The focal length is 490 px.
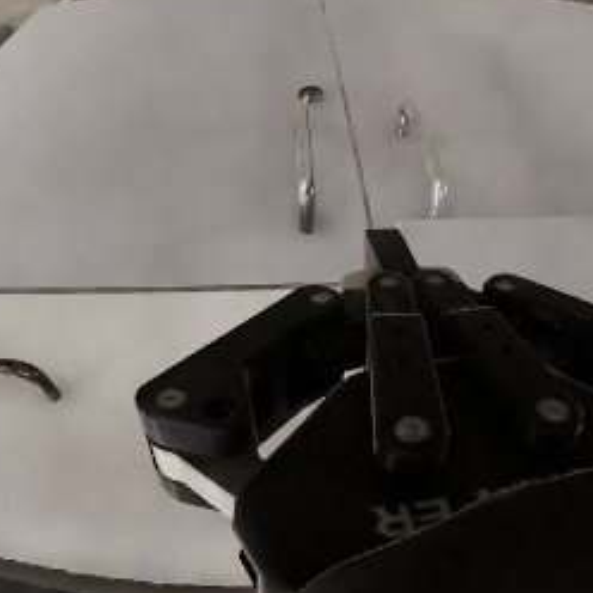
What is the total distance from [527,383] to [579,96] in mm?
462

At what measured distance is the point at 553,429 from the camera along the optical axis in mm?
71

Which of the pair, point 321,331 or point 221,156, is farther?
point 221,156

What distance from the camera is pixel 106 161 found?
0.346 meters

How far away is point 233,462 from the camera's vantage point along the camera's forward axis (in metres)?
0.086

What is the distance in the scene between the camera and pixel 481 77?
42.1 centimetres

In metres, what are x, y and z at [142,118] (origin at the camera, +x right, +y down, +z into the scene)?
(-0.132, -0.148, 0.380)

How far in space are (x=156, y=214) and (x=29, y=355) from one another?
0.123 m

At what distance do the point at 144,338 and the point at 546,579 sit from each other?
0.243 m

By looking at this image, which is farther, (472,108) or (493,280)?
(472,108)

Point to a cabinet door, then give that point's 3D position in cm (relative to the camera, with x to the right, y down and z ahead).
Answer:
(175, 106), at (-10.5, -16.2, 39.0)

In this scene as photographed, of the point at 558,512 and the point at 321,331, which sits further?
the point at 321,331

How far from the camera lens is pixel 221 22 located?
1.653 feet

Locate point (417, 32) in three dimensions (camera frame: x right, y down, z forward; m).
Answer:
(0.137, -0.297, 0.485)

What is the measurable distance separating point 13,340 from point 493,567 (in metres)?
0.280

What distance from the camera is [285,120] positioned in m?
0.372

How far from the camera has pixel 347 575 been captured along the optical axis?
1.75 inches

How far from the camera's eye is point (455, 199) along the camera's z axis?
1.032 feet
